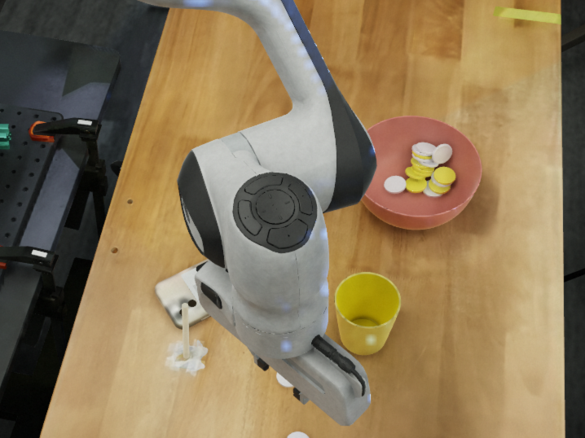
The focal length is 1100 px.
[request] how long the yellow cup near column 359, row 299 is? Give it in centimeters.
[reply] 10 cm
[request] Can I get the width of the yellow cup near column 359, row 299? Give it in centimeters.
[reply] 7 cm
[request] What's the range from the camera to the yellow cup near column 359, row 299? Give it in centimeters.
[reply] 133 cm
